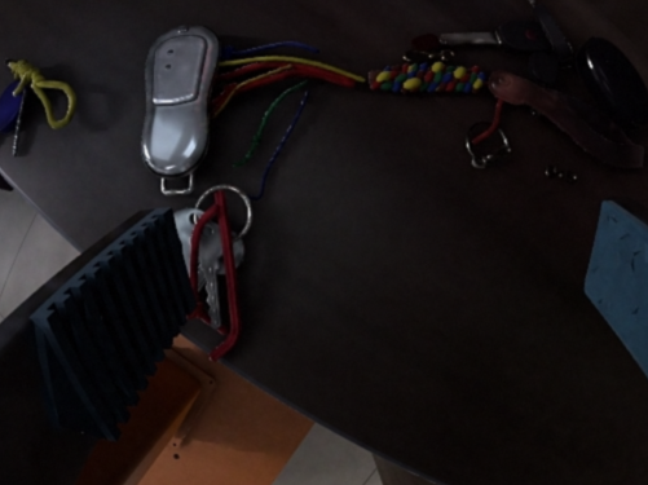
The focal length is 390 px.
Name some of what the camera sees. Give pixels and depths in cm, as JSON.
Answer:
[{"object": "keys", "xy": [13, 102], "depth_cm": 19.1}, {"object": "red lanyard", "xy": [232, 282], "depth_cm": 18.8}, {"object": "multicolored braided strap", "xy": [220, 105], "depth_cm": 19.7}, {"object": "silver key fob", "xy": [176, 151], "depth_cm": 18.2}, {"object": "black car key fob", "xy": [600, 75], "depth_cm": 19.1}]

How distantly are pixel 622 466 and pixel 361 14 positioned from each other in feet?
1.20

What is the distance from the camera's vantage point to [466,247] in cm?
20.3

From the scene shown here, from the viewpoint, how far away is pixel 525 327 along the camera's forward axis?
0.20 m

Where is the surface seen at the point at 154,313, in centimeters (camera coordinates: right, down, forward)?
(-3.3, 1.3, 7.0)

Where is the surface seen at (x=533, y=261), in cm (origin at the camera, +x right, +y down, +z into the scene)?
(12.0, 1.0, 20.4)

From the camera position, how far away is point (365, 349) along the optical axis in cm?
19.9

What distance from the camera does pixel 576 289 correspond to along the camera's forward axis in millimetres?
204

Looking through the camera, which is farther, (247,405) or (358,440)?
(247,405)

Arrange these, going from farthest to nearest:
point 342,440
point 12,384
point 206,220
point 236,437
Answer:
point 342,440
point 236,437
point 206,220
point 12,384

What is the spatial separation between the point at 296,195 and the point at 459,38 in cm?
13.5

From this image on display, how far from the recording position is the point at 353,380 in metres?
0.20

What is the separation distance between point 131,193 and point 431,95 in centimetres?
17.5

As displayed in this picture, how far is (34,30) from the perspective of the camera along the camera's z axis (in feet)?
0.67

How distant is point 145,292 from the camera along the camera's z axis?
0.224ft

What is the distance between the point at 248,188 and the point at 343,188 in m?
0.05

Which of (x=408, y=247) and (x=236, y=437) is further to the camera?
(x=236, y=437)

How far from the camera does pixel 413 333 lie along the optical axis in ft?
0.66
